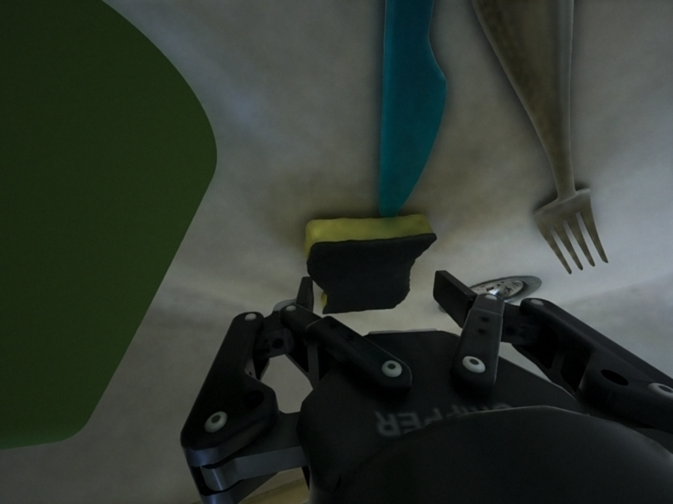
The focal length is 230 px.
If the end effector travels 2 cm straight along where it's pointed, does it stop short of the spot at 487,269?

yes

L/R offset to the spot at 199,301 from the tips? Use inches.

left 5.6 in

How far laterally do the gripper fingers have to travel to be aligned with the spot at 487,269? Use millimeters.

right 117 mm

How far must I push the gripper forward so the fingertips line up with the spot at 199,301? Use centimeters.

2.3 cm

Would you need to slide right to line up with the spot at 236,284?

no

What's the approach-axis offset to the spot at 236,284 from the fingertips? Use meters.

0.017 m

